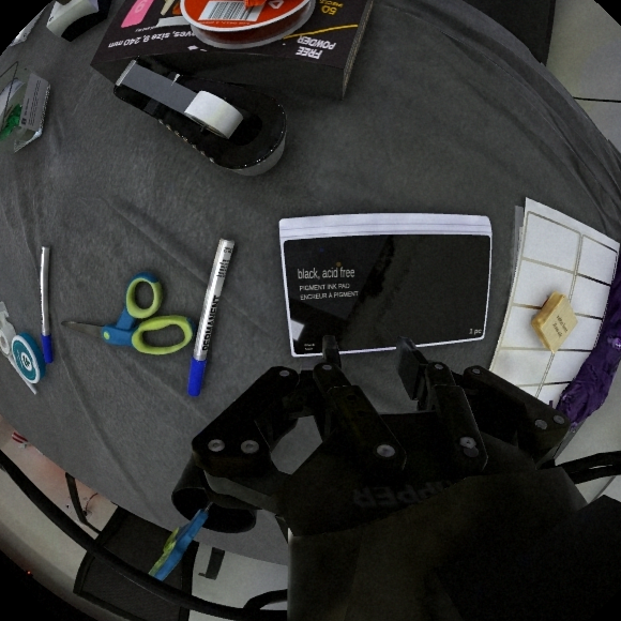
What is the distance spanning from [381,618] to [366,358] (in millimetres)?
253

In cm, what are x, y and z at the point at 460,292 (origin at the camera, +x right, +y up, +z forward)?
(13.6, 1.6, 23.1)

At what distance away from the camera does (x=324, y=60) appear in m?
0.143

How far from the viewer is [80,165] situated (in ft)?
0.694

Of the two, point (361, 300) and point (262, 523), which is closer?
point (361, 300)

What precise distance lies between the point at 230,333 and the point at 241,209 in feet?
0.382

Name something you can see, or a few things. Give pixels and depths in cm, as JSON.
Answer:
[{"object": "small clear tape dispenser", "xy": [4, 337], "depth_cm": 25.7}, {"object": "black tape dispenser", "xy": [183, 106], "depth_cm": 16.0}]

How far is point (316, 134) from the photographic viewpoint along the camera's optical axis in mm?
211

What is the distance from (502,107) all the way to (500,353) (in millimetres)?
269

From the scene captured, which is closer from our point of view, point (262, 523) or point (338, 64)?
point (338, 64)

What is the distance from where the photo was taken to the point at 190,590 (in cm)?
59.3

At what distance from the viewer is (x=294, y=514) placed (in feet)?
0.181

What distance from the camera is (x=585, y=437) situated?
0.295 meters

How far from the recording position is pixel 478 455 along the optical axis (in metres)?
0.062

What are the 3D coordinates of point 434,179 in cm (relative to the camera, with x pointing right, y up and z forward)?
(11.0, 11.8, 21.8)

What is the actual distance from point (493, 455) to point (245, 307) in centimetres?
22.3

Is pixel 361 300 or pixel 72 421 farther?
pixel 72 421

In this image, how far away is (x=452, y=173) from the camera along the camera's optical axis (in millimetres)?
216
